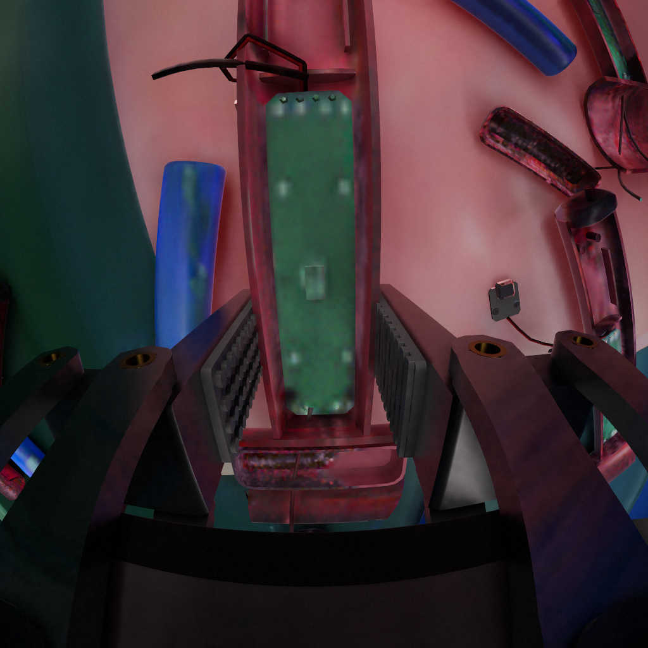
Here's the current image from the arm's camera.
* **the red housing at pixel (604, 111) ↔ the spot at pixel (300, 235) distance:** 7 inches
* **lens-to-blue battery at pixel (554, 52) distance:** 3 inches
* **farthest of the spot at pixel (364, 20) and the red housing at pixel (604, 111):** the red housing at pixel (604, 111)
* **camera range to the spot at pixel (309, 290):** 4 inches
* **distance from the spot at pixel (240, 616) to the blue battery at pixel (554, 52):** 7 inches
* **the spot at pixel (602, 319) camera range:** 5 inches
